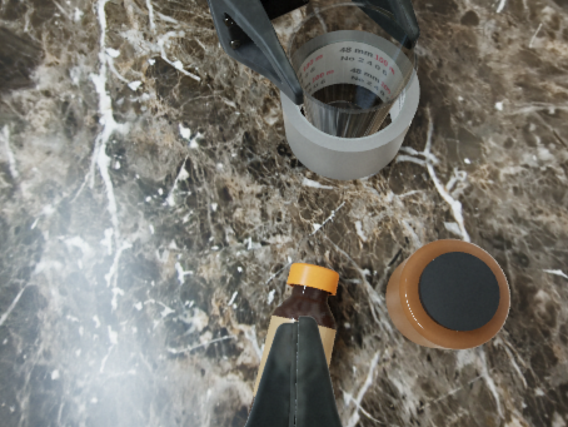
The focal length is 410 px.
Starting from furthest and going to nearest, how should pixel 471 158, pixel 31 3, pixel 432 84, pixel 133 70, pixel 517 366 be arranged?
pixel 31 3, pixel 133 70, pixel 432 84, pixel 471 158, pixel 517 366

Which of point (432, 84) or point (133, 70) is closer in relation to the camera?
point (432, 84)

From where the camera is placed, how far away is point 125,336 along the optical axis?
293 mm

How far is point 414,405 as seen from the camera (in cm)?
26.6

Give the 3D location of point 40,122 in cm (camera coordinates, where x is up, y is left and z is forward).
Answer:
(7.4, 19.6, 34.8)

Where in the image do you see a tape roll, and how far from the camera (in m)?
[319,152], 0.279 m

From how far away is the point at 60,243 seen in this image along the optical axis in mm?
317

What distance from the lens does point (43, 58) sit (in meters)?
0.366

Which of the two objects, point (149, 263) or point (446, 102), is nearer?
point (149, 263)

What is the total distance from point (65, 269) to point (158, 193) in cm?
8.5

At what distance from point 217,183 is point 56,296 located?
0.139m

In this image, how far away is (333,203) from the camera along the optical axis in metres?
0.310

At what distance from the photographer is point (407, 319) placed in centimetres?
23.4

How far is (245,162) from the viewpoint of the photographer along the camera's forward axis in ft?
1.066

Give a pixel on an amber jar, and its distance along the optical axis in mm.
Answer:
(402, 302), 234 mm

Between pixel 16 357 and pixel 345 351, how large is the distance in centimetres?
22.6

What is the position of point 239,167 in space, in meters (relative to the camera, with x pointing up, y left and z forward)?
(0.036, 0.034, 0.324)

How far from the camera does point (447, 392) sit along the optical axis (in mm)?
267

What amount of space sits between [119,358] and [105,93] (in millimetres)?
211
